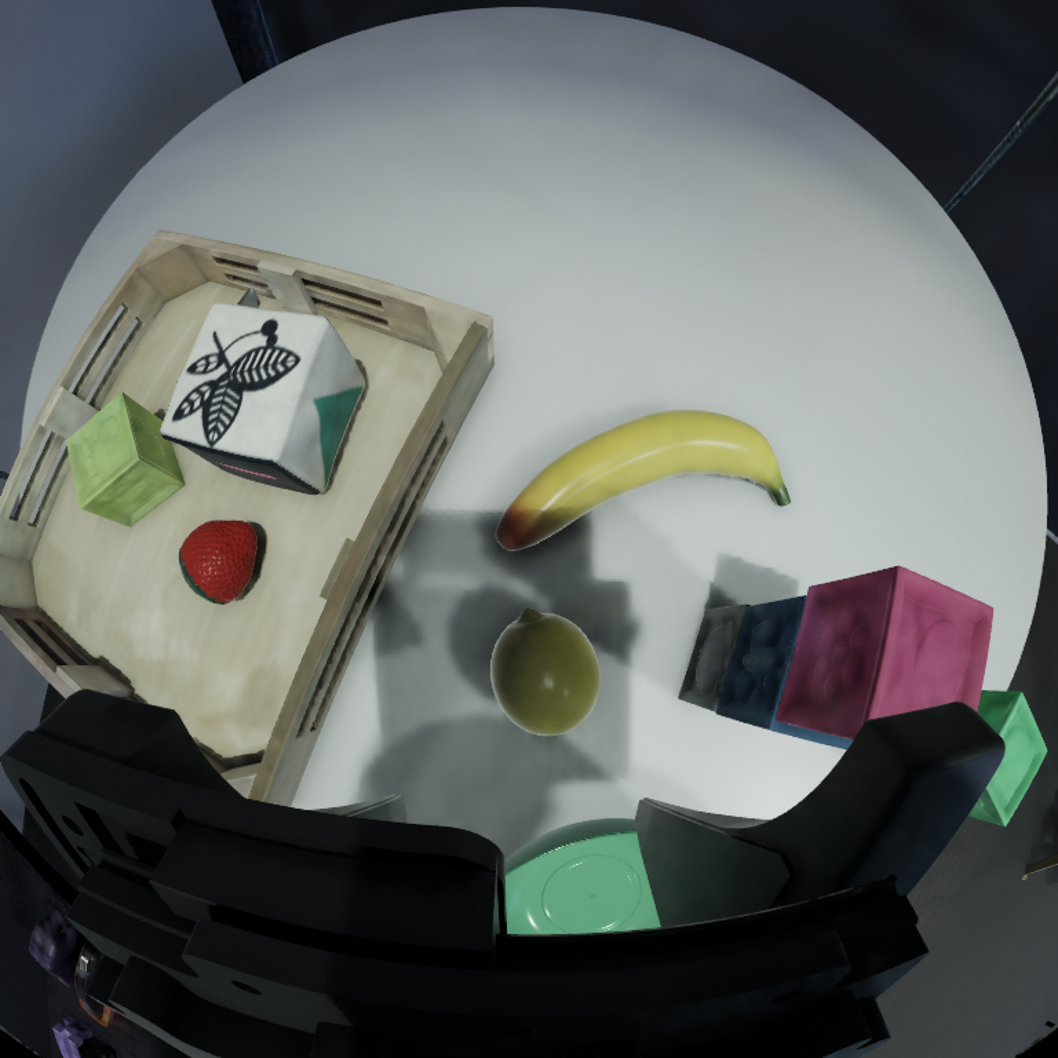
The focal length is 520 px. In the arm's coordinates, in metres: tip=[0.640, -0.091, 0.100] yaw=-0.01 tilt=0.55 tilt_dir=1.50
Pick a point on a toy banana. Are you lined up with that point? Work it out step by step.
Toy banana: pixel (733, 442)
Where the gripper would land: (513, 738)
Gap right in the image: about 0.119 m
Gap up in the image: about 0.160 m
Image right, in the arm's axes = (cos(yaw), sin(yaw)) = (cos(-0.01), sin(-0.01)) = (1.000, -0.010)
Image up, in the arm's axes = (-sin(yaw), cos(yaw)) = (0.010, 1.000)
Move = gap right * image right + gap up * image up = 0.119 * (1.000, -0.010) + 0.160 * (0.010, 1.000) = (0.121, 0.159) m
Goal = tip + move = (0.640, -0.091) + (0.121, 0.159) = (0.761, 0.068) m
Distance to move = sqrt(0.121^2 + 0.159^2) = 0.200 m
Lined up (within 0.02 m)? 0.200 >= 0.02, so no
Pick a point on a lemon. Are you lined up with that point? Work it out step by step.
Lemon: pixel (559, 678)
Where the gripper would land: (513, 738)
Gap right in the image: about 0.020 m
Gap up in the image: about 0.038 m
Image right, in the arm's axes = (cos(yaw), sin(yaw)) = (cos(-0.01), sin(-0.01)) = (1.000, -0.010)
Image up, in the arm's axes = (-sin(yaw), cos(yaw)) = (0.010, 1.000)
Move = gap right * image right + gap up * image up = 0.020 * (1.000, -0.010) + 0.038 * (0.010, 1.000) = (0.020, 0.038) m
Goal = tip + move = (0.640, -0.091) + (0.020, 0.038) = (0.660, -0.053) m
Distance to move = sqrt(0.020^2 + 0.038^2) = 0.043 m
Lined up (within 0.02 m)? 0.043 >= 0.02, so no
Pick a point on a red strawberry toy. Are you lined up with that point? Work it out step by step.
Red strawberry toy: pixel (208, 550)
Where the gripper would land: (513, 738)
Gap right in the image: about -0.162 m
Gap up in the image: about 0.092 m
Image right, in the arm's axes = (cos(yaw), sin(yaw)) = (cos(-0.01), sin(-0.01)) = (1.000, -0.010)
Image up, in the arm's axes = (-sin(yaw), cos(yaw)) = (0.010, 1.000)
Move = gap right * image right + gap up * image up = -0.162 * (1.000, -0.010) + 0.092 * (0.010, 1.000) = (-0.161, 0.094) m
Goal = tip + move = (0.640, -0.091) + (-0.161, 0.094) = (0.479, 0.003) m
Distance to move = sqrt((-0.161)^2 + 0.094^2) = 0.186 m
Lined up (within 0.02 m)? 0.186 >= 0.02, so no
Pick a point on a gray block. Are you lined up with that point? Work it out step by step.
Gray block: pixel (715, 637)
Where the gripper would land: (513, 738)
Gap right in the image: about 0.104 m
Gap up in the image: about 0.055 m
Image right, in the arm's axes = (cos(yaw), sin(yaw)) = (cos(-0.01), sin(-0.01)) = (1.000, -0.010)
Image up, in the arm's axes = (-sin(yaw), cos(yaw)) = (0.010, 1.000)
Move = gap right * image right + gap up * image up = 0.104 * (1.000, -0.010) + 0.055 * (0.010, 1.000) = (0.105, 0.054) m
Goal = tip + move = (0.640, -0.091) + (0.105, 0.054) = (0.745, -0.037) m
Distance to move = sqrt(0.105^2 + 0.054^2) = 0.118 m
Lined up (within 0.02 m)? 0.118 >= 0.02, so no
